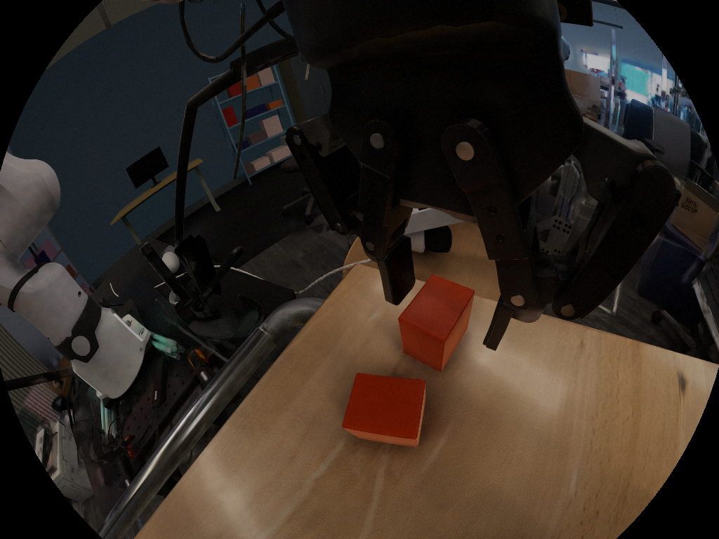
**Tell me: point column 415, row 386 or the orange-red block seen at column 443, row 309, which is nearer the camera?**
point column 415, row 386

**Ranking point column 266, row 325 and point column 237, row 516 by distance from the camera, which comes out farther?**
point column 266, row 325

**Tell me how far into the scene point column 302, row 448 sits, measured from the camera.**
116 mm

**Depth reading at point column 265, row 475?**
105 mm

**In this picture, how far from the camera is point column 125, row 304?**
461 mm

